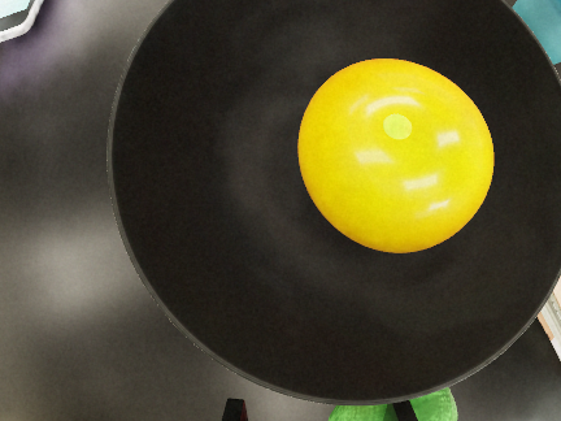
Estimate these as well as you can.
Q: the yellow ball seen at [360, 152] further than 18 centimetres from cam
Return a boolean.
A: False
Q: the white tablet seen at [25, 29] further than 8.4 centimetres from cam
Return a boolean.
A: True
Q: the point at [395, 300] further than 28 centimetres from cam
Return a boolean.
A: False
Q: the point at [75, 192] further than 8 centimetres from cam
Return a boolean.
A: True
